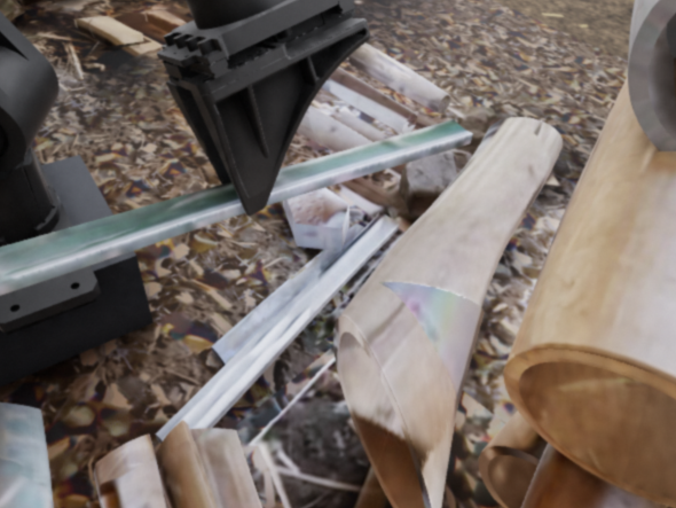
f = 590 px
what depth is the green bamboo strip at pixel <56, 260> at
Estimated at 11.9 in.
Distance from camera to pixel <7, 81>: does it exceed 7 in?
Yes.
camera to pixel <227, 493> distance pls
It's 14.7 in away.
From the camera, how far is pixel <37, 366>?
That's 18.8 in.
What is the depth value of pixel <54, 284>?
Maybe 16.4 in.
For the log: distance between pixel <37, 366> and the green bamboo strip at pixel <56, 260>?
That's roughly 8.7 in.
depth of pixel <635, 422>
Depth: 12.8 in.
